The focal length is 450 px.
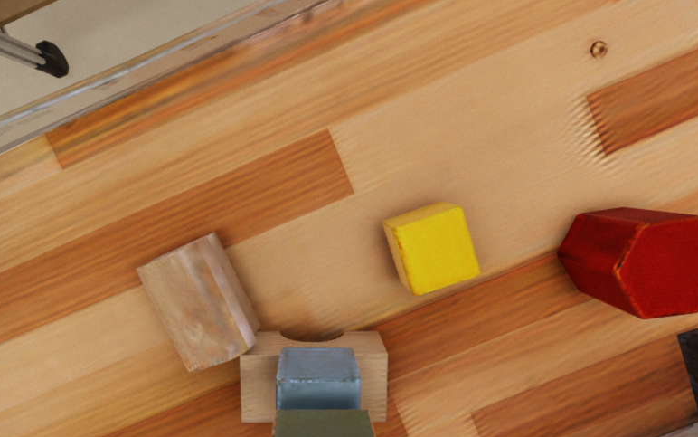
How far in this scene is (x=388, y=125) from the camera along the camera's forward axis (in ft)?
0.66

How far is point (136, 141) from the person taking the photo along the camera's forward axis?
0.19 meters

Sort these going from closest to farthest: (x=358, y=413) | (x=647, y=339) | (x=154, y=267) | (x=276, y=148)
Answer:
(x=358, y=413) < (x=154, y=267) < (x=276, y=148) < (x=647, y=339)

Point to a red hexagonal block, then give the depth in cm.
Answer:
(624,274), 17.4 cm

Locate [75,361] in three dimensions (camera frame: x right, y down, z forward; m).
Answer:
(-0.131, 0.068, 0.201)

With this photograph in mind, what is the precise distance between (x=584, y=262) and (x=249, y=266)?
14.3 cm

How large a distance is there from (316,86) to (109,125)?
0.09 m

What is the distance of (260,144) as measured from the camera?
19.8cm

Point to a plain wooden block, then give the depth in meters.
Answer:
[202,320], 0.173 meters

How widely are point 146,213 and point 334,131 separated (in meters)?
0.09

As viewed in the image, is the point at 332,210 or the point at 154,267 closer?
the point at 154,267

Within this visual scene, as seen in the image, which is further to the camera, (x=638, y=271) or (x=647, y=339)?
(x=647, y=339)

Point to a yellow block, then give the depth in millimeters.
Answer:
(440, 257), 180 millimeters

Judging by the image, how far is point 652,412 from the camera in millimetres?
227

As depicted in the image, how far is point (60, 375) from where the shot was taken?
0.20 m

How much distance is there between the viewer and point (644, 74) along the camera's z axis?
0.21 meters

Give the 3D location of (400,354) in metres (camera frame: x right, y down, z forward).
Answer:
(0.024, 0.065, 0.214)

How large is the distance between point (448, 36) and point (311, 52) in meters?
0.06

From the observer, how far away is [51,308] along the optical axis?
7.78 inches

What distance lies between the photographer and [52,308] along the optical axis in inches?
7.78
